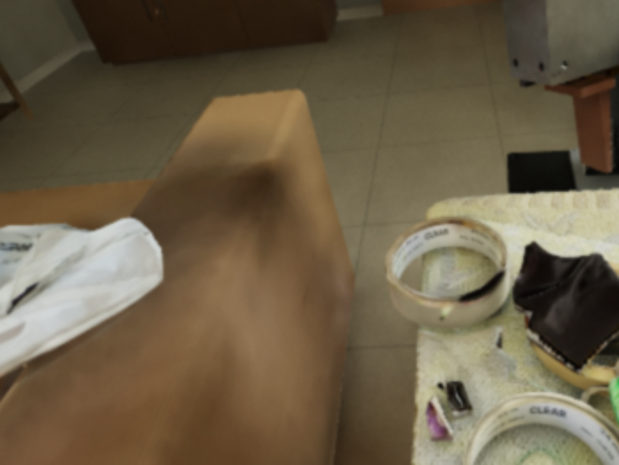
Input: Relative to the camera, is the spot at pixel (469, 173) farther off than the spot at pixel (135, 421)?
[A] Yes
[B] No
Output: [A] Yes
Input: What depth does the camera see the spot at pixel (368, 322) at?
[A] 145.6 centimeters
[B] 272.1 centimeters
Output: [A] 145.6 centimeters
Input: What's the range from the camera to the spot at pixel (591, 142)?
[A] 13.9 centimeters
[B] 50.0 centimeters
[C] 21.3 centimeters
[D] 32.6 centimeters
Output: [D] 32.6 centimeters
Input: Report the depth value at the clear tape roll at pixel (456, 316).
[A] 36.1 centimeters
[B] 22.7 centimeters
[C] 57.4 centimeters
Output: [A] 36.1 centimeters
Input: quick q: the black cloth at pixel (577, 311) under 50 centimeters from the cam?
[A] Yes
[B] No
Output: [A] Yes
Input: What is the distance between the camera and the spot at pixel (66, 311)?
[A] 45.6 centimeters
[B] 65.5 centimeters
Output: [B] 65.5 centimeters
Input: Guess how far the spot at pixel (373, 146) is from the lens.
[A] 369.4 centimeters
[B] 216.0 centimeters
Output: [B] 216.0 centimeters
